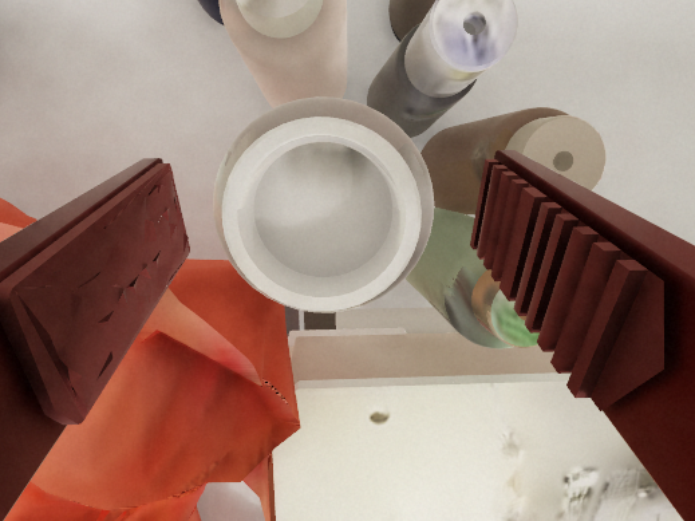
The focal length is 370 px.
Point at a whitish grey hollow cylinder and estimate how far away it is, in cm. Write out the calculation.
Position in the image: (322, 202)
Opposite edges: (213, 204), (433, 204)
Span in pixels = 433 − 213 = 220 px
Physical span ≈ 6.0 cm
Distance = focal length × physical span / span in pixels = 370 × 6.0 / 220 = 10.1 cm
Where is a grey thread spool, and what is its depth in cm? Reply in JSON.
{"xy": [468, 48], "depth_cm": 11.8}
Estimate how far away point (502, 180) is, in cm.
6.7
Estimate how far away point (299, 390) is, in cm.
15.5
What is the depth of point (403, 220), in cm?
8.1
